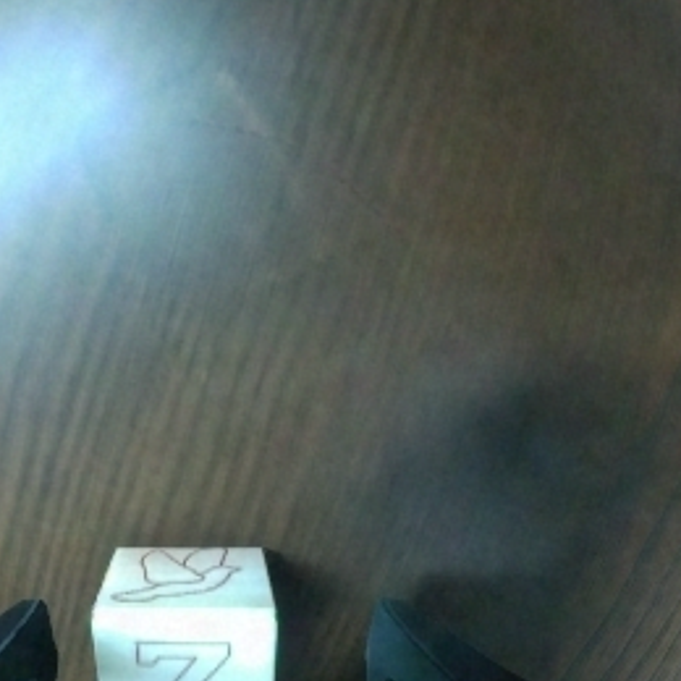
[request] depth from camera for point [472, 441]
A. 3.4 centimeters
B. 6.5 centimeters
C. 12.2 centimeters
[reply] C. 12.2 centimeters
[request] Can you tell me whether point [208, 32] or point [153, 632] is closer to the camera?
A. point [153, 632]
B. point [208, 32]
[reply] A. point [153, 632]
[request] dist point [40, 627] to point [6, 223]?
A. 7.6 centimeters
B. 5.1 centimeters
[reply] A. 7.6 centimeters
